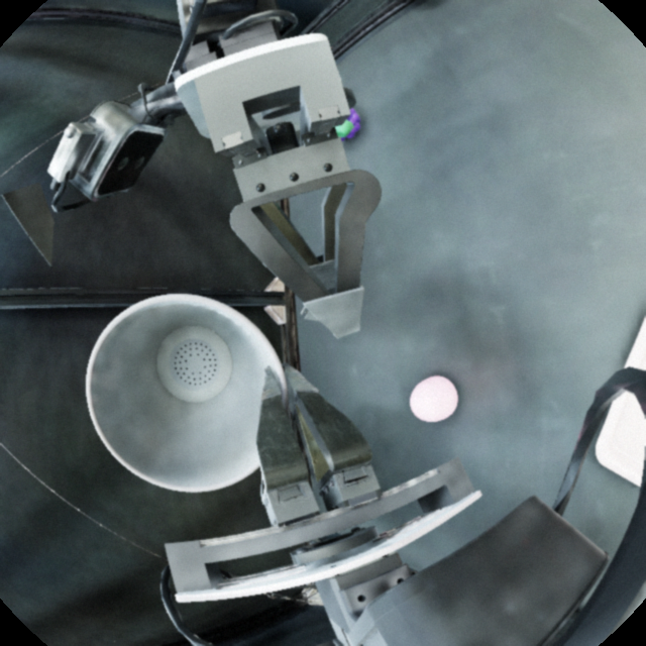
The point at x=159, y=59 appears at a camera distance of 34.7 centimeters.
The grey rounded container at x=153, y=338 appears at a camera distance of 21.9 centimeters.
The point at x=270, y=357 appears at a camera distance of 16.8 centimeters.
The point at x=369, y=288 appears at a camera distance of 34.5 centimeters.
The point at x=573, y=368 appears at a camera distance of 17.2 centimeters.
